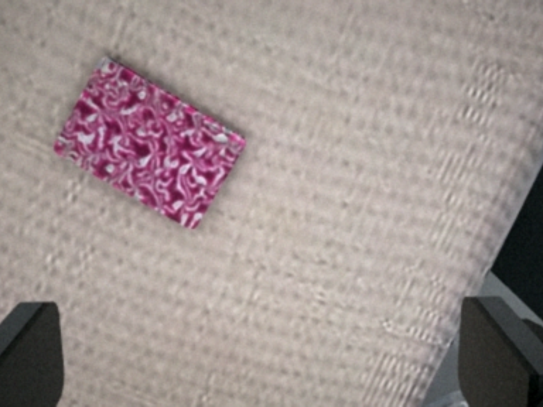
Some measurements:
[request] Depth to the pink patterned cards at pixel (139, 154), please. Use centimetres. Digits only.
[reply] 36.5
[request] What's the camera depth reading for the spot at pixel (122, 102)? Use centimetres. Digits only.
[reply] 35.8
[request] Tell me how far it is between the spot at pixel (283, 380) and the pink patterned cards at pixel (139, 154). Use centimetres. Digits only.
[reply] 15.7
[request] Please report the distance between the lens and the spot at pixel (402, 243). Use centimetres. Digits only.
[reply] 38.6
